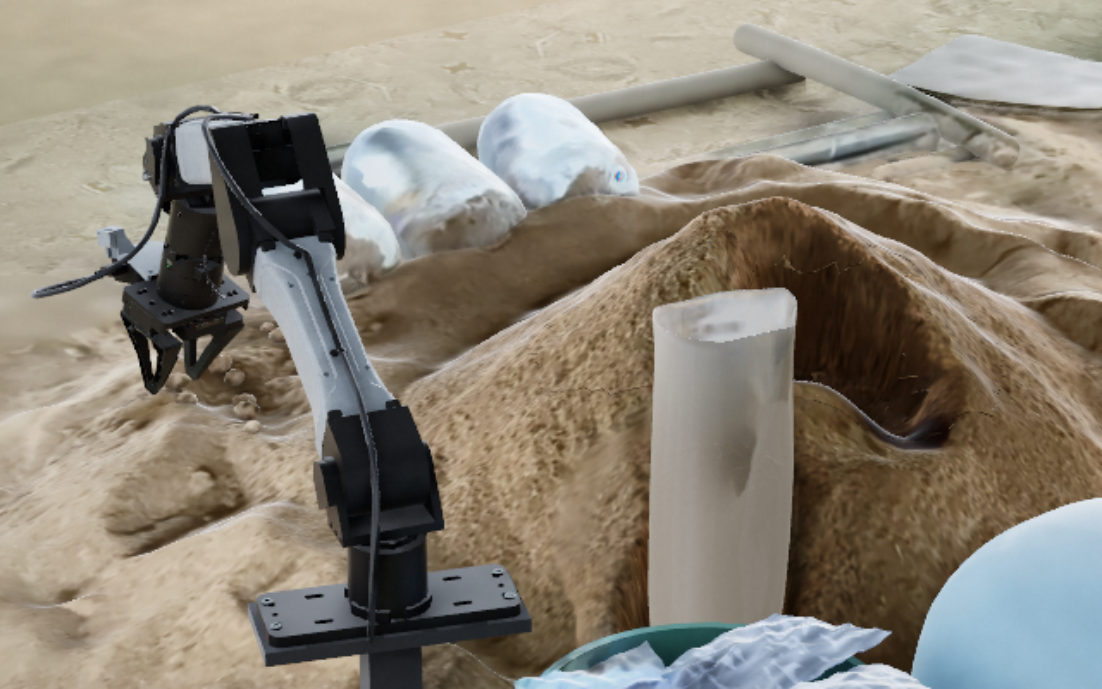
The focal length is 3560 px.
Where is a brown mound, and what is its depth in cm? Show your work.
Location: (772, 228)
Opposite edges: (760, 200), (766, 266)
Size in the image = √((766 − 760)² + (266 − 200)²) = 66 px
Actual size ≈ 6.0 cm
Distance from the camera = focal length × actual size / size in the image = 3560 × 6.0 / 66 = 323.6 cm
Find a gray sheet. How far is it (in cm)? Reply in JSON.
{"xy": [1030, 85], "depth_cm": 413.6}
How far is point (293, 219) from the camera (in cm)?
288.4
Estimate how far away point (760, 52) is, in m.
4.163
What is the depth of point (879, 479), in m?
2.967
